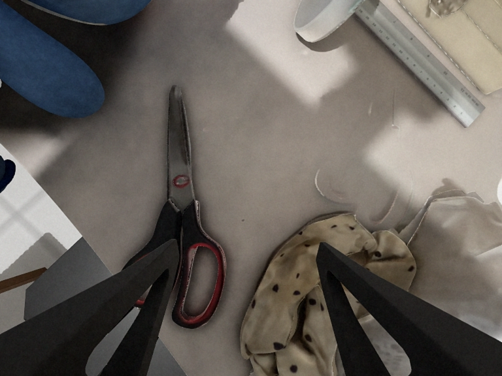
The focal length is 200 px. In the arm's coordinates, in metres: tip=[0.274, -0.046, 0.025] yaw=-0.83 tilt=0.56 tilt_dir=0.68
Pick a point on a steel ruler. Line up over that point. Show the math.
Steel ruler: at (461, 101)
Spot straight below the gripper: (244, 231)
Gap right in the image ≈ 0.223 m
Gap up in the image ≈ 0.139 m
Image right, in the arm's axes = (cos(yaw), sin(yaw)) = (cos(-0.83), sin(-0.83)) = (0.675, -0.738)
Image up, in the arm's axes = (-sin(yaw), cos(yaw)) = (0.738, 0.675)
Move = gap right × image right + gap up × image up = 0.223 × (0.675, -0.738) + 0.139 × (0.738, 0.675) = (0.253, -0.071) m
Goal = tip + move = (0.274, -0.046) + (0.253, -0.071) = (0.527, -0.117) m
Length of the move = √(0.253² + (-0.071)²) = 0.263 m
Lined up before moving (within 0.02 m)? 0.263 ≥ 0.02, so no
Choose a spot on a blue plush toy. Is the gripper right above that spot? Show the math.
Blue plush toy: at (45, 81)
Spot straight below the gripper: (244, 231)
Gap right in the image ≈ -0.120 m
Gap up in the image ≈ 0.094 m
Image right, in the arm's axes = (cos(yaw), sin(yaw)) = (cos(-0.83), sin(-0.83)) = (0.675, -0.738)
Image up, in the arm's axes = (-sin(yaw), cos(yaw)) = (0.738, 0.675)
Move = gap right × image right + gap up × image up = -0.120 × (0.675, -0.738) + 0.094 × (0.738, 0.675) = (-0.012, 0.152) m
Goal = tip + move = (0.274, -0.046) + (-0.012, 0.152) = (0.262, 0.106) m
Length of the move = √((-0.012)² + 0.152²) = 0.152 m
Lined up (within 0.02 m)? 0.152 ≥ 0.02, so no
